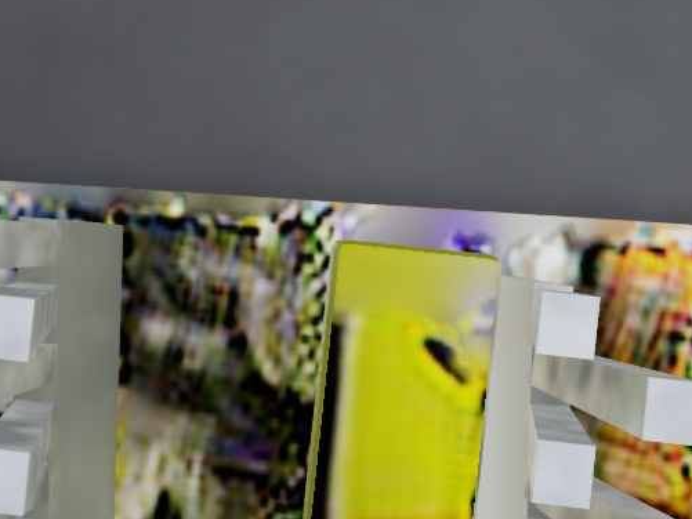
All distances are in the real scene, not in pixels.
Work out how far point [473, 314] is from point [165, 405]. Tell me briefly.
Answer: The distance is about 5.4 centimeters.
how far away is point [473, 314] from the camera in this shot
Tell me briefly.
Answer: The depth is 9.7 centimeters.
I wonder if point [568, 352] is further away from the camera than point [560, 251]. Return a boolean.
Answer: false
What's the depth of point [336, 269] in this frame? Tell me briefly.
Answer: Point [336, 269] sits about 9.8 centimeters away.
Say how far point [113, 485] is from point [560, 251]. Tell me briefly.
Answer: 5.8 centimeters
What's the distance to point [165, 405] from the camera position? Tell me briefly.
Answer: Maybe 13.9 centimeters.
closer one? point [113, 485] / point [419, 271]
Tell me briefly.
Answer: Point [419, 271] is closer to the camera.
